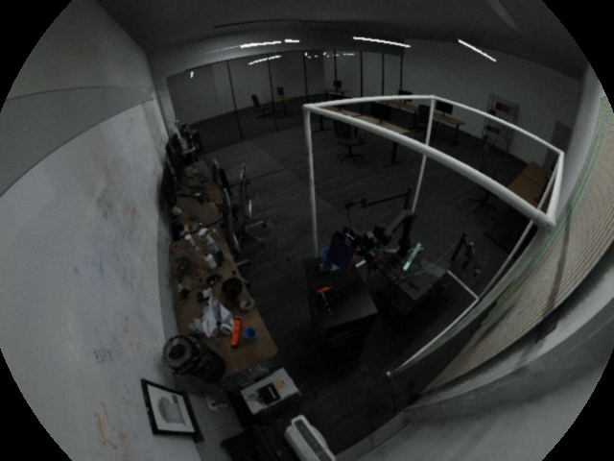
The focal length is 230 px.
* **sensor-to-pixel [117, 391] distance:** 0.468 metres
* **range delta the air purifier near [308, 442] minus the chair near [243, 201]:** -1.600 metres
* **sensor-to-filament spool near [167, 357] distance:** 0.845 metres
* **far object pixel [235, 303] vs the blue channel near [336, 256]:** Pixel [235, 303]
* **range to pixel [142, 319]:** 0.970 metres
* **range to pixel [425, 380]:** 1.529 metres
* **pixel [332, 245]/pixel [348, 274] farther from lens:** Pixel [348, 274]
